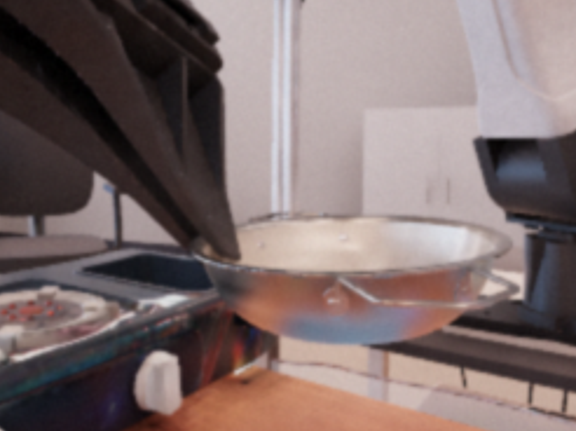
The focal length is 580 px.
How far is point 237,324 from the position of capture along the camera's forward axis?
0.33 metres

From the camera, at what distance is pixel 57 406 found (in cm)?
22.0

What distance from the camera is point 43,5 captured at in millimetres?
161

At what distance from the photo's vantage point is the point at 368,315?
6.13 inches

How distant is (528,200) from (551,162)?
38 mm

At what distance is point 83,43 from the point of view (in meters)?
0.17

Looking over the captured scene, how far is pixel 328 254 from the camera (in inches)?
9.39

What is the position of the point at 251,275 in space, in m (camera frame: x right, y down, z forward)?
(-0.011, 0.016, 0.160)

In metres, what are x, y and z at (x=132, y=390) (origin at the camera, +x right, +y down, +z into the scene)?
(-0.071, 0.078, 0.256)

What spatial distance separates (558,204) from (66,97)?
321 mm

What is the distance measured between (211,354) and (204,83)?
0.16 meters

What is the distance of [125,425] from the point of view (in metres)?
0.26

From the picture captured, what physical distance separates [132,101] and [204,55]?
56 millimetres

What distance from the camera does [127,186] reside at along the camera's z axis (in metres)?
0.19

